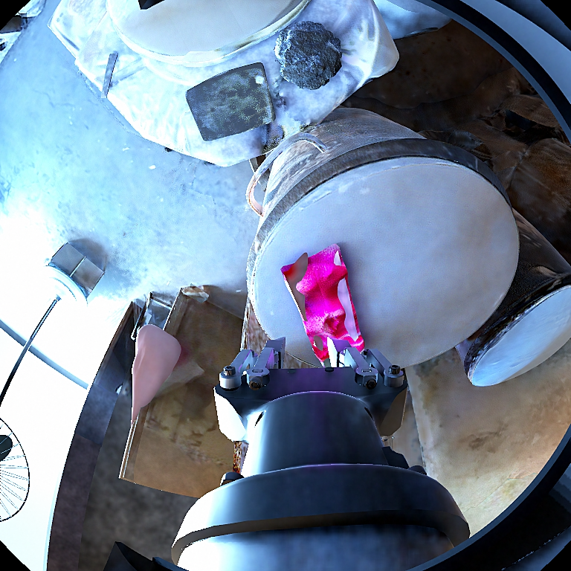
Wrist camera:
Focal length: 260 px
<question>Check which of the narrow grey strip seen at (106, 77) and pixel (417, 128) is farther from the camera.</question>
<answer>Pixel (417, 128).</answer>
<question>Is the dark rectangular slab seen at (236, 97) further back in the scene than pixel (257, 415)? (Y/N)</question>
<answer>Y.</answer>
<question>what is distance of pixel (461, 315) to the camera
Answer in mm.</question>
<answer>337 mm.</answer>
